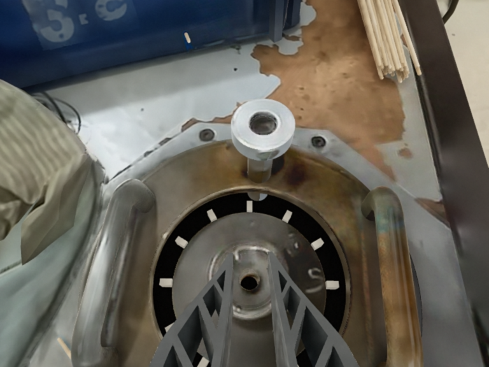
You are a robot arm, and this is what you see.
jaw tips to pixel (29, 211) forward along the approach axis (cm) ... 11
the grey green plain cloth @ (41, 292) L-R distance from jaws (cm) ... left by 15
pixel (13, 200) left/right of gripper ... left
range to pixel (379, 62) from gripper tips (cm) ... 28
